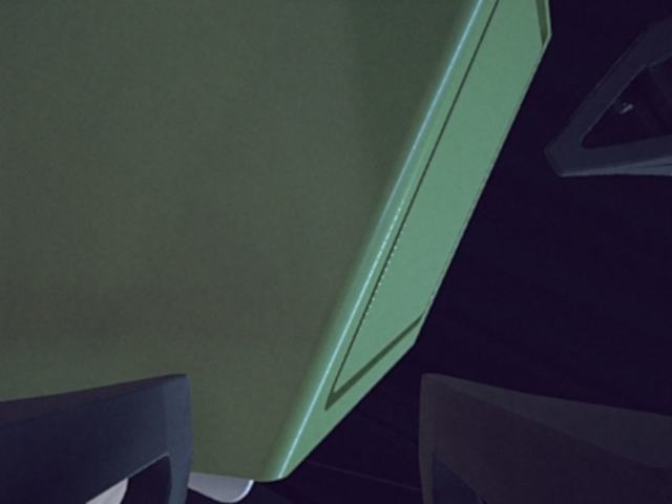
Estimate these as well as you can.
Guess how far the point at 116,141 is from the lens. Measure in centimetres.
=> Around 15cm.
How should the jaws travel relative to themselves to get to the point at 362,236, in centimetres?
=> 1cm to the right, 2cm up, 3cm forward.
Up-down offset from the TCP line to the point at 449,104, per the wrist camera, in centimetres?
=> 4cm up.
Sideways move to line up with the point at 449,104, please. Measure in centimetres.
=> 3cm to the right.
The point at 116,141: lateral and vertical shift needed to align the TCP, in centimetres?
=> 4cm to the left, 4cm up.
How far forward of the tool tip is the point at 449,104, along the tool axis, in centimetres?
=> Around 4cm.
